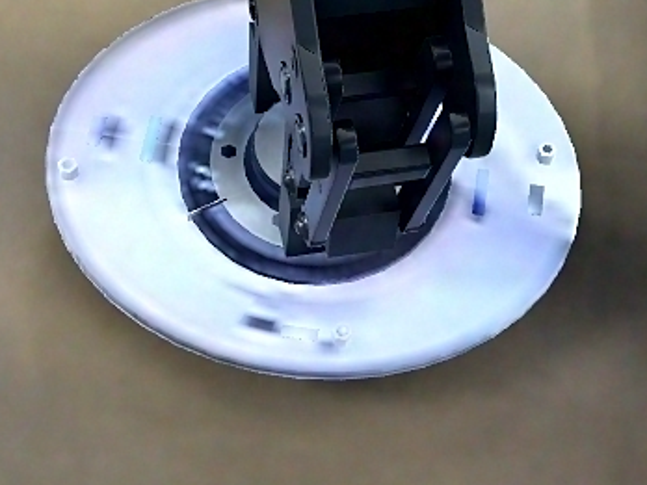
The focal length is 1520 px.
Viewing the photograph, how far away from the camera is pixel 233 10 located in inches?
11.77

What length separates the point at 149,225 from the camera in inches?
10.80

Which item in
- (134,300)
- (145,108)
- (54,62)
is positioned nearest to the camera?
(134,300)

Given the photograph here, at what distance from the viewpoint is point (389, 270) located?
10.67 inches

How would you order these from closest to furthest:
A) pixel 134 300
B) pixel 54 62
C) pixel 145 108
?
pixel 134 300 → pixel 145 108 → pixel 54 62

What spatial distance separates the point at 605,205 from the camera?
1.007 ft

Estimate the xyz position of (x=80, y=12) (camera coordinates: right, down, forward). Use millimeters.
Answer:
(-51, -49, 323)

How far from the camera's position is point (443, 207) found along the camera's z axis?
0.28 meters

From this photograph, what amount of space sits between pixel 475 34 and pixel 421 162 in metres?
0.02

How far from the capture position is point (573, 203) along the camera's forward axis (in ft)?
0.92

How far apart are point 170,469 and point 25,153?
7.4 centimetres

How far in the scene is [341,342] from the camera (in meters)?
0.26

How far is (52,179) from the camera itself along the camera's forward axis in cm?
27.9

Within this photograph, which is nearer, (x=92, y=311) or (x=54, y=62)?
(x=92, y=311)

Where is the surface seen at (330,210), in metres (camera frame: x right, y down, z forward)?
(0.001, -0.005, 0.220)

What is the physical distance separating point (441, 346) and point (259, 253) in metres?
0.04

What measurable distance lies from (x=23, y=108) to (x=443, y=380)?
0.10 metres

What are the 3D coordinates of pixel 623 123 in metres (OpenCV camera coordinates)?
(0.063, -0.025, 0.317)

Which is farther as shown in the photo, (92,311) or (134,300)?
(92,311)

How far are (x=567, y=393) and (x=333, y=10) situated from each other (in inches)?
4.50

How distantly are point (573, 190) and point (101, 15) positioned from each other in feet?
0.36

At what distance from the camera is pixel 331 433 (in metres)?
0.28
